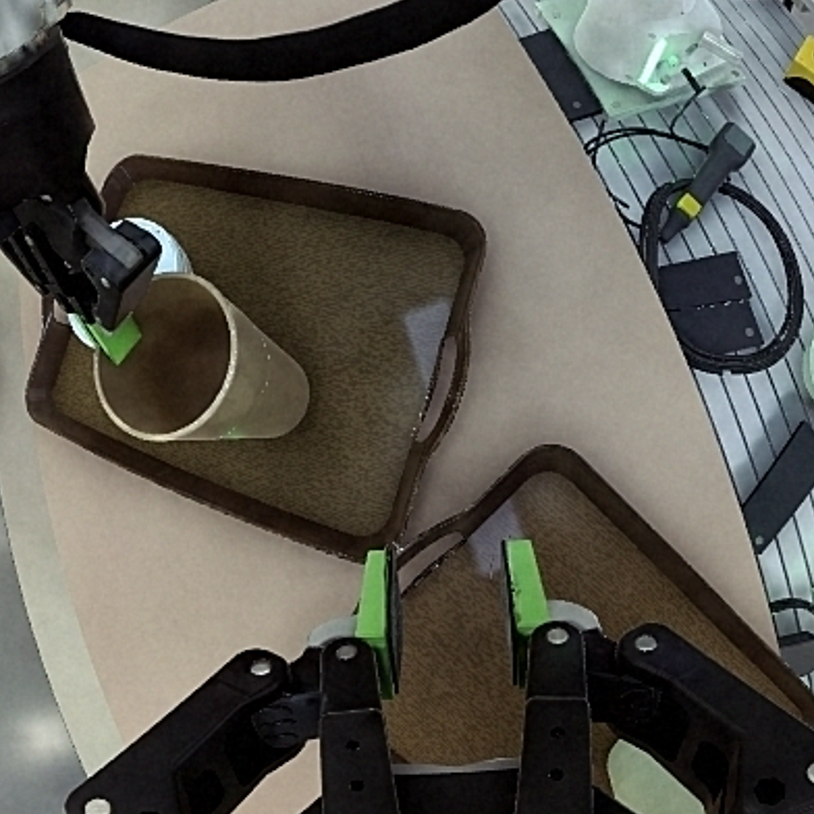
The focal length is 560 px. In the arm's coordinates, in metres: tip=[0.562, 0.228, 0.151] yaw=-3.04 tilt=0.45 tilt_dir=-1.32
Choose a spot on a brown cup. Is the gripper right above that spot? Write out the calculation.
Brown cup: pixel (177, 360)
Going straight down, the gripper lands at: (469, 514)
Error right in the picture ≈ -0.178 m
Error up in the picture ≈ 0.108 m
Picture right, in the arm's axes = (cos(yaw), sin(yaw)) = (cos(-3.04), sin(-3.04)) = (-0.995, -0.101)
Picture up, in the arm's axes = (-sin(yaw), cos(yaw)) = (0.101, -0.995)
Move = error right * picture right + error up * picture up = -0.178 * (-0.995, -0.101) + 0.108 * (0.101, -0.995) = (0.188, -0.089) m
Goal = tip + move = (0.562, 0.228) + (0.188, -0.089) = (0.750, 0.139) m
Distance to move = sqrt(0.188^2 + (-0.089)^2) = 0.208 m
Lined up (within 0.02 m)? 0.208 >= 0.02, so no
